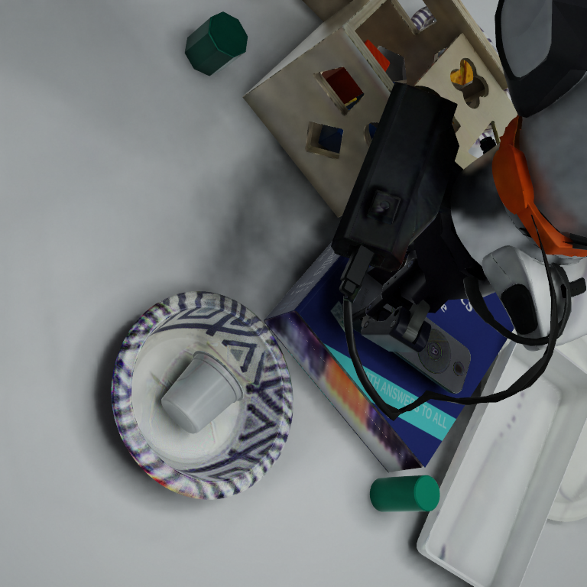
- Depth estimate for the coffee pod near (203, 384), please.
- Approx. 66.5 cm.
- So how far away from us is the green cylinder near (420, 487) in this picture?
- Approx. 74.5 cm.
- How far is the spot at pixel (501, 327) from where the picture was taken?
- Approx. 55.5 cm.
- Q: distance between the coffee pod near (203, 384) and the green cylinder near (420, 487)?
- Approx. 20.9 cm.
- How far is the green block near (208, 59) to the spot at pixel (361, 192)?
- Approx. 26.5 cm.
